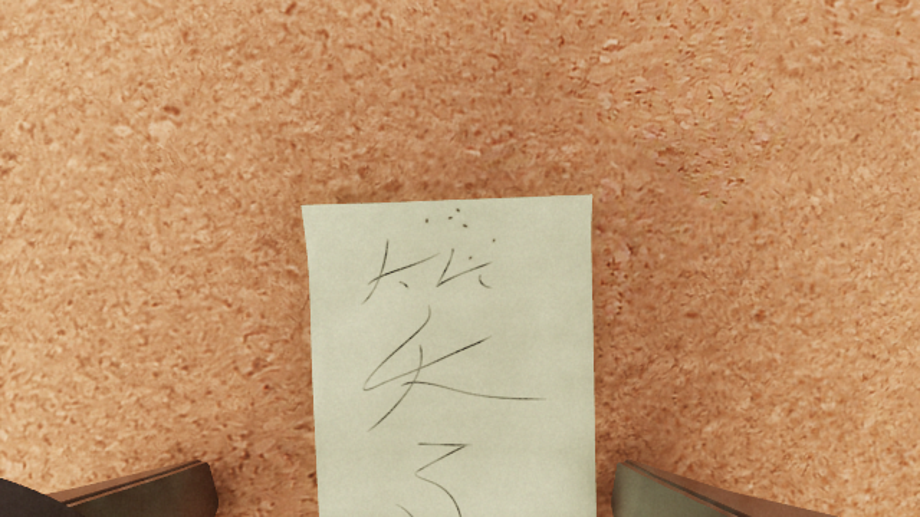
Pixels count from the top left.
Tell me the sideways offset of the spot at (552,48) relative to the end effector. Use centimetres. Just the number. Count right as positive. 2.5
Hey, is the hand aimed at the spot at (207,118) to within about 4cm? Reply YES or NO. NO
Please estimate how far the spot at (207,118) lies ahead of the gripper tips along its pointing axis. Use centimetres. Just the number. 3.6
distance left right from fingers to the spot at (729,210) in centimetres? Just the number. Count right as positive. 5.7
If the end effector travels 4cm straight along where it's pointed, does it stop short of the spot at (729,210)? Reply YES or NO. NO
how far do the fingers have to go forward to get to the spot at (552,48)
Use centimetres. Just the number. 4.1
